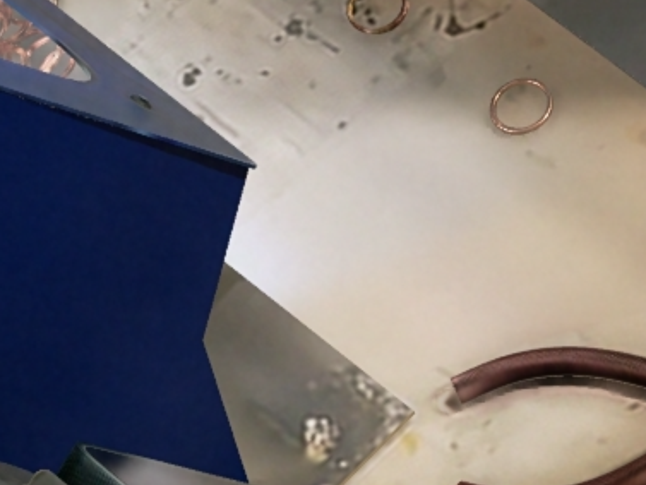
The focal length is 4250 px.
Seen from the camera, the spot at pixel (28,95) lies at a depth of four feet.
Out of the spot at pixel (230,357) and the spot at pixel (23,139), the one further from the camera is the spot at pixel (230,357).
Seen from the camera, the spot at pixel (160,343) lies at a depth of four feet.
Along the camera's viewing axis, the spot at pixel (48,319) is four feet out.
